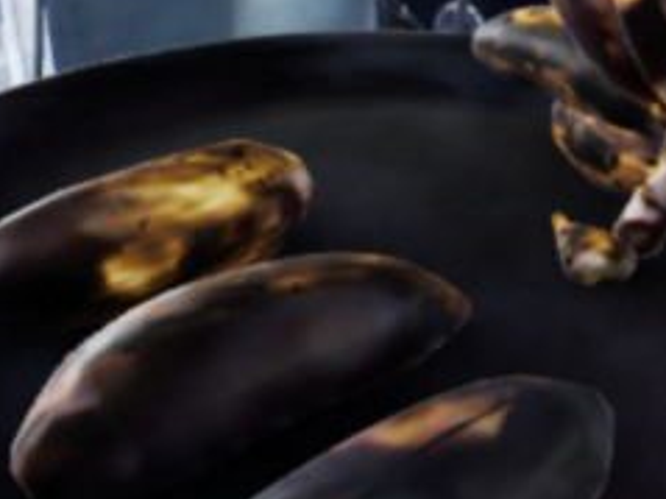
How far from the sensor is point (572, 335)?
0.511ft

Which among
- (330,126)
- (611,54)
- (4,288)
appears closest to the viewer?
(4,288)

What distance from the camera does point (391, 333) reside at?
5.18 inches

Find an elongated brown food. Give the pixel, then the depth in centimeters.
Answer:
(121, 441), 10.9 centimeters

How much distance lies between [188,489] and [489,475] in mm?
50

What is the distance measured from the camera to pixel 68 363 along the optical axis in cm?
11.7

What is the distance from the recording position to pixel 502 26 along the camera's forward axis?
0.221 metres

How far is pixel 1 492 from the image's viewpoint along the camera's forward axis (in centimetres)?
12.2

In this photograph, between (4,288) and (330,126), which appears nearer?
(4,288)

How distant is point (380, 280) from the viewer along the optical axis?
0.437 ft

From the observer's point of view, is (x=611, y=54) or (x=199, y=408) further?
(x=611, y=54)

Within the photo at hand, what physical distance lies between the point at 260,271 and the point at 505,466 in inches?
2.01

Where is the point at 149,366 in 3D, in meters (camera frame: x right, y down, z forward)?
(-0.027, 0.017, 0.112)

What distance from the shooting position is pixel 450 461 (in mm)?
97

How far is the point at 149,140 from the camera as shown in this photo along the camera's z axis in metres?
0.228

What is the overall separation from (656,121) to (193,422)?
0.410ft

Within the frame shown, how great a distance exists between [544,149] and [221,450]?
0.150 m

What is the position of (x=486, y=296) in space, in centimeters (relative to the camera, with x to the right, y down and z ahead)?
(3.3, 1.0, 16.6)

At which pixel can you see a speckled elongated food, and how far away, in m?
(71, 269), 0.141 m
